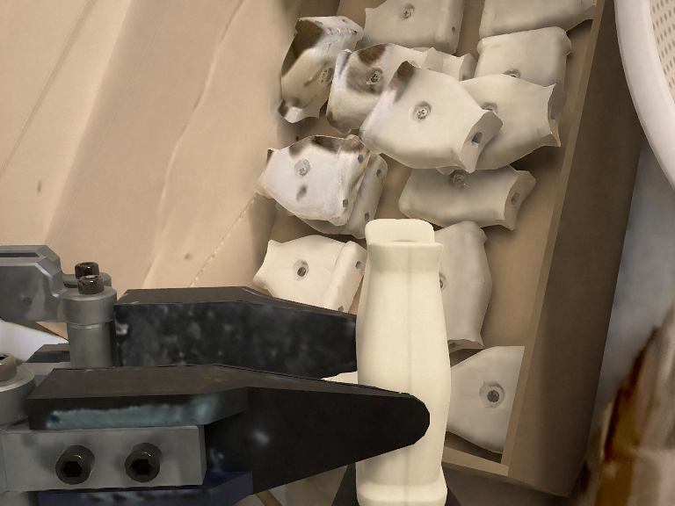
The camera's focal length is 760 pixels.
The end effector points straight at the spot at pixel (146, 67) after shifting 3.3 inches to the left and 2.5 inches up.
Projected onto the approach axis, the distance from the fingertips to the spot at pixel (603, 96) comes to 3.8 inches.
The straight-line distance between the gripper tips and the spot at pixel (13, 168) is 7.5 inches.
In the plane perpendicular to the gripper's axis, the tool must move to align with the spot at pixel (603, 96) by 2.8 inches to the right and 2.5 inches up.
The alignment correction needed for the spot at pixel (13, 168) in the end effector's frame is 5.2 inches to the left and 1.2 inches up.
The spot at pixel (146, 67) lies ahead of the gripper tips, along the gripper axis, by 6.2 inches.
